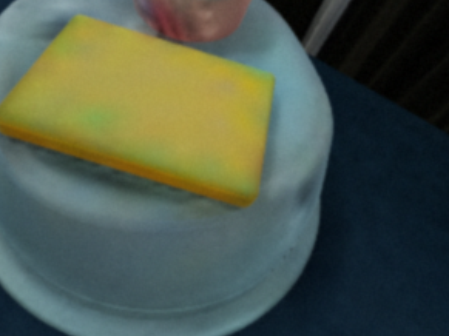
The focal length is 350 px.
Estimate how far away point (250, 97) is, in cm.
15.5
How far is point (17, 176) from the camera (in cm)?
13.5
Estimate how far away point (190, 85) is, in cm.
15.3
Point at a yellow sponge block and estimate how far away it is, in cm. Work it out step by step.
Pixel: (159, 119)
Endpoints: (28, 70), (266, 143)
Apparent size = √((266 - 28)² + (143 - 70)²) = 249 px
Real size ≈ 10.3 cm
Distance = focal length · real size / apparent size = 350 · 10.3 / 249 = 14.5 cm
